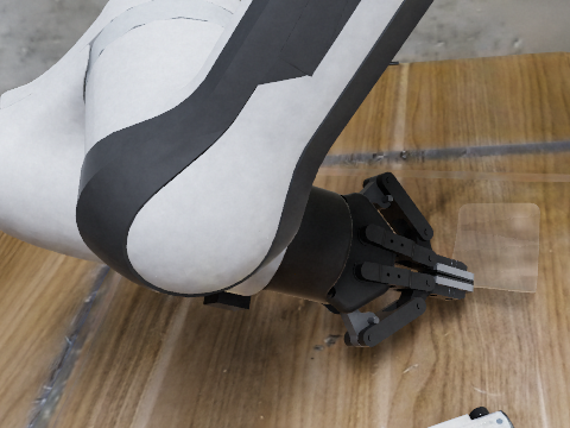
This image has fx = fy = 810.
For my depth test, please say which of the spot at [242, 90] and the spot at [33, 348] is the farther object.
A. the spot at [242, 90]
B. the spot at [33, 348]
B
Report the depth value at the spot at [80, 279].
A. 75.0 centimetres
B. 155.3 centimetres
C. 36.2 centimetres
A
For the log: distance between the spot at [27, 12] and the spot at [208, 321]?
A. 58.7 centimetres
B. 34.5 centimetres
A
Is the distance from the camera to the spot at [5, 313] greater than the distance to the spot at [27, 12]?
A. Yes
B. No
B
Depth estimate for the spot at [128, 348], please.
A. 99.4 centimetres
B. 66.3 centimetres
B
